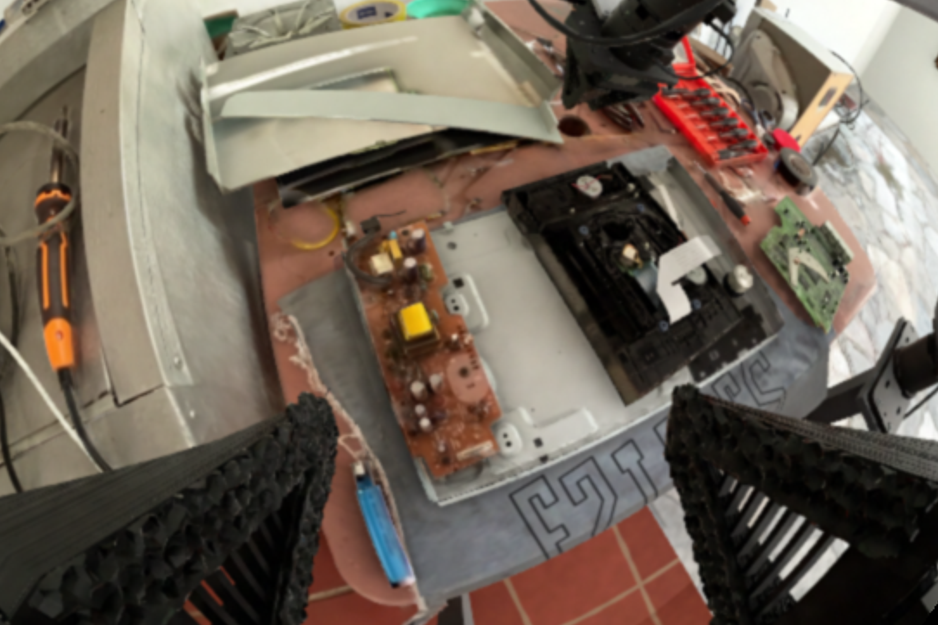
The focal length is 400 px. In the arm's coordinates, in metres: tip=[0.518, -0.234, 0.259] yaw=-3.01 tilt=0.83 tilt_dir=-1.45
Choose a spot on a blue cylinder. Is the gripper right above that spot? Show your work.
Blue cylinder: at (390, 558)
Going straight down, the gripper lands at: (471, 460)
Error right in the picture: about -0.054 m
Error up in the picture: about -0.071 m
Picture right, in the arm's axes = (cos(yaw), sin(yaw)) = (cos(-3.01), sin(-3.01)) = (-0.991, -0.131)
Picture up, in the arm's axes = (-sin(yaw), cos(yaw)) = (0.131, -0.991)
Move = error right * picture right + error up * picture up = -0.054 * (-0.991, -0.131) + (-0.071) * (0.131, -0.991) = (0.044, 0.077) m
New position = tip + move = (0.518, -0.234) + (0.044, 0.077) = (0.562, -0.157) m
Length of the move = sqrt(0.044^2 + 0.077^2) = 0.089 m
Lined up (within 0.02 m)? 0.089 >= 0.02, so no
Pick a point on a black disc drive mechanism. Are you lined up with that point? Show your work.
Black disc drive mechanism: at (627, 329)
Going straight down, the gripper lands at: (471, 460)
Error right in the picture: about 0.124 m
Error up in the picture: about 0.093 m
Picture right, in the arm's axes = (cos(yaw), sin(yaw)) = (cos(-3.01), sin(-3.01)) = (-0.991, -0.131)
Picture up, in the arm's axes = (-sin(yaw), cos(yaw)) = (0.131, -0.991)
Move = error right * picture right + error up * picture up = 0.124 * (-0.991, -0.131) + 0.093 * (0.131, -0.991) = (-0.111, -0.108) m
New position = tip + move = (0.518, -0.234) + (-0.111, -0.108) = (0.407, -0.342) m
Length of the move = sqrt((-0.111)^2 + (-0.108)^2) = 0.155 m
Lined up (within 0.02 m)? 0.155 >= 0.02, so no
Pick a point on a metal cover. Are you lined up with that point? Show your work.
Metal cover: at (237, 153)
Going straight down, the gripper lands at: (471, 460)
Error right in the picture: about -0.223 m
Error up in the picture: about 0.253 m
Picture right, in the arm's axes = (cos(yaw), sin(yaw)) = (cos(-3.01), sin(-3.01)) = (-0.991, -0.131)
Picture up, in the arm's axes = (-sin(yaw), cos(yaw)) = (0.131, -0.991)
Move = error right * picture right + error up * picture up = -0.223 * (-0.991, -0.131) + 0.253 * (0.131, -0.991) = (0.254, -0.222) m
New position = tip + move = (0.518, -0.234) + (0.254, -0.222) = (0.772, -0.456) m
Length of the move = sqrt(0.254^2 + (-0.222)^2) = 0.337 m
Lined up (within 0.02 m)? 0.337 >= 0.02, so no
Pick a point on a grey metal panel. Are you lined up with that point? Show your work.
Grey metal panel: at (251, 108)
Going straight down, the gripper lands at: (471, 460)
Error right in the picture: about -0.227 m
Error up in the picture: about 0.314 m
Picture right, in the arm's axes = (cos(yaw), sin(yaw)) = (cos(-3.01), sin(-3.01)) = (-0.991, -0.131)
Picture up, in the arm's axes = (-sin(yaw), cos(yaw)) = (0.131, -0.991)
Move = error right * picture right + error up * picture up = -0.227 * (-0.991, -0.131) + 0.314 * (0.131, -0.991) = (0.266, -0.281) m
New position = tip + move = (0.518, -0.234) + (0.266, -0.281) = (0.784, -0.515) m
Length of the move = sqrt(0.266^2 + (-0.281)^2) = 0.387 m
Lined up (within 0.02 m)? 0.387 >= 0.02, so no
